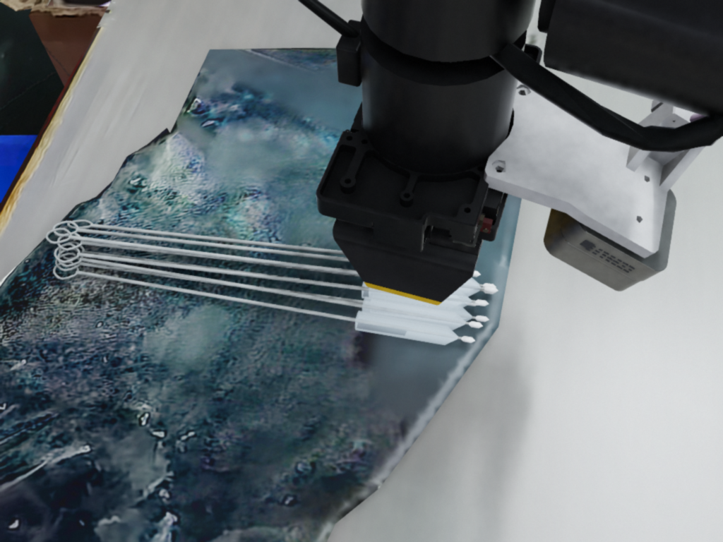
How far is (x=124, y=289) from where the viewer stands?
0.441m

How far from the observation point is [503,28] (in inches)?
9.61

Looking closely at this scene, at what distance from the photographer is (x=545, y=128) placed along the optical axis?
303 millimetres

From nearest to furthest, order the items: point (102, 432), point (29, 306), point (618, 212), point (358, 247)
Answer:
1. point (618, 212)
2. point (358, 247)
3. point (102, 432)
4. point (29, 306)

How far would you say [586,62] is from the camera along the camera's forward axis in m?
0.225

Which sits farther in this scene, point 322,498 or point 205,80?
point 205,80

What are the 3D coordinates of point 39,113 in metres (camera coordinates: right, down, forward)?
(-0.588, -0.289, 1.467)

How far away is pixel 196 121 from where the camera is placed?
50.8 centimetres

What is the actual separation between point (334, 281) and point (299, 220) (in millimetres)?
47

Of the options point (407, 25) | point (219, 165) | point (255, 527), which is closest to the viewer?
point (407, 25)

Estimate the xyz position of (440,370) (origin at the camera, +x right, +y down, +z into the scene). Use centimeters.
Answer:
(4.0, 5.1, 40.6)

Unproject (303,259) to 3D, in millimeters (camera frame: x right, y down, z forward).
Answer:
(-32, -6, 447)

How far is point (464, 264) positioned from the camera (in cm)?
32.0

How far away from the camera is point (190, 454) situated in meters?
0.387

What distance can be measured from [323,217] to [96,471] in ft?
0.598

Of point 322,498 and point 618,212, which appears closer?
point 618,212

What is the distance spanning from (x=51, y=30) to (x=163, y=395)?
2.268ft

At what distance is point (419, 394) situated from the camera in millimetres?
400

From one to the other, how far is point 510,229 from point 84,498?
0.262m

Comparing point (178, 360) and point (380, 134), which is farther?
point (178, 360)

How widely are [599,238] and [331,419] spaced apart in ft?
0.546

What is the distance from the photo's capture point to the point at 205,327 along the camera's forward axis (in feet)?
1.396

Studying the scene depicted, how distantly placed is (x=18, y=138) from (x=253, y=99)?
0.716 m
